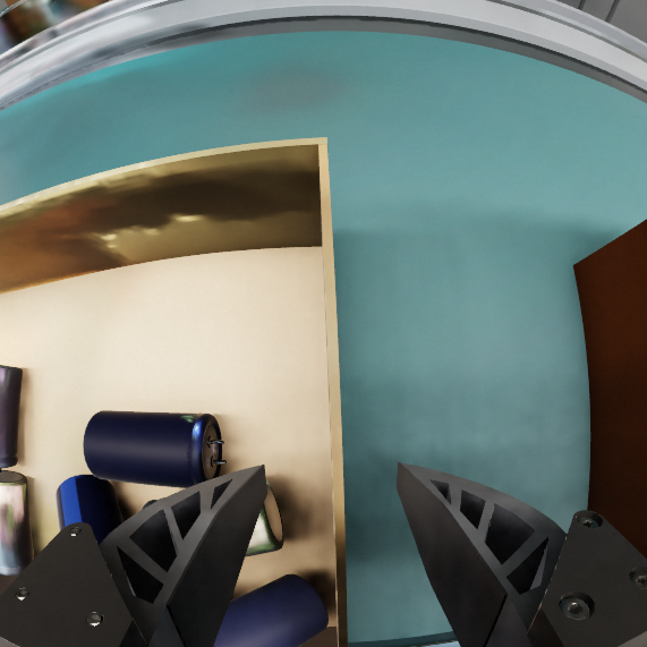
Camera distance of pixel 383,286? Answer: Around 195 mm.
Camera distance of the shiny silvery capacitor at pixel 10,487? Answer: Around 141 mm.
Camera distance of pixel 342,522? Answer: Around 89 mm.
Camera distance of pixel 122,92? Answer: Around 243 mm.
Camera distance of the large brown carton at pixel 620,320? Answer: Around 155 mm.
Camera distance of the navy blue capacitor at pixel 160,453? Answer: Around 136 mm.
